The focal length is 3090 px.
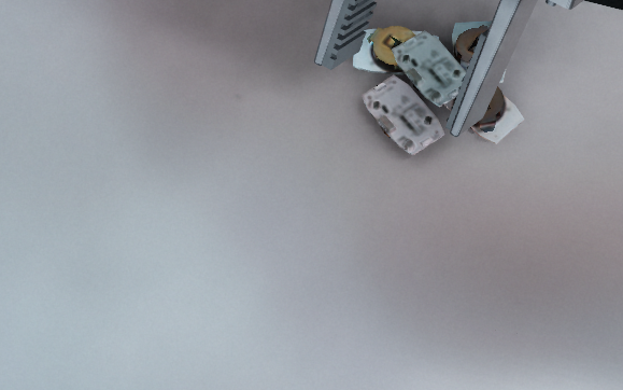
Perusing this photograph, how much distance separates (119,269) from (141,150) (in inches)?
1.92

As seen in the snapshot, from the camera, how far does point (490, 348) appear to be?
1.067 metres

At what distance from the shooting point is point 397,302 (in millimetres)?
1076

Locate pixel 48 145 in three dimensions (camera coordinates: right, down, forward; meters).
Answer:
(-0.094, -0.018, 1.107)

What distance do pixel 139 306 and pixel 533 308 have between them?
0.449 ft

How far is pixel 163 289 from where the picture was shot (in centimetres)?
107.9

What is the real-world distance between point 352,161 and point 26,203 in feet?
0.383

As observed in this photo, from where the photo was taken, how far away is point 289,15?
1.134 meters

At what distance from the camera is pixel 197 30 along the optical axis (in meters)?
1.131

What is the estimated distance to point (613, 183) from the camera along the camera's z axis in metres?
1.099

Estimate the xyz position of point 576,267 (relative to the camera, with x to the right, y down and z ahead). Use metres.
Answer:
(0.093, 0.025, 1.082)

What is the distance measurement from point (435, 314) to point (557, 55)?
0.115m

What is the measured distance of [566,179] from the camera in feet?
3.608

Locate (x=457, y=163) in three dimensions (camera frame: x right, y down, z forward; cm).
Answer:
(5.2, -1.1, 110.3)

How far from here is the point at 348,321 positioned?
3.518 ft

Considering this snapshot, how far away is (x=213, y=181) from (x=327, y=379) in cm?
8.8

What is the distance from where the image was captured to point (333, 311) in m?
1.074

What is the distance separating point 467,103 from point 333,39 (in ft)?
0.176
